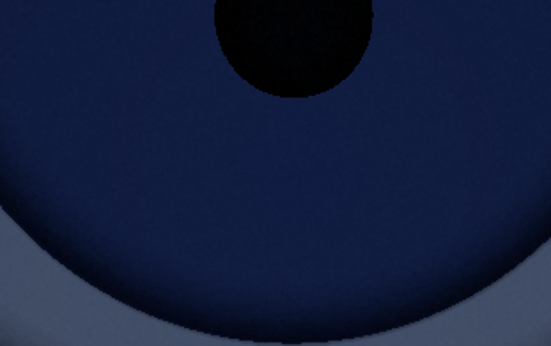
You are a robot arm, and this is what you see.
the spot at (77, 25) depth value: 17 millimeters
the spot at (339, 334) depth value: 21 millimeters
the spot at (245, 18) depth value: 20 millimeters
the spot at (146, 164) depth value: 19 millimeters
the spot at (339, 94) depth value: 18 millimeters
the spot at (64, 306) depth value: 17 millimeters
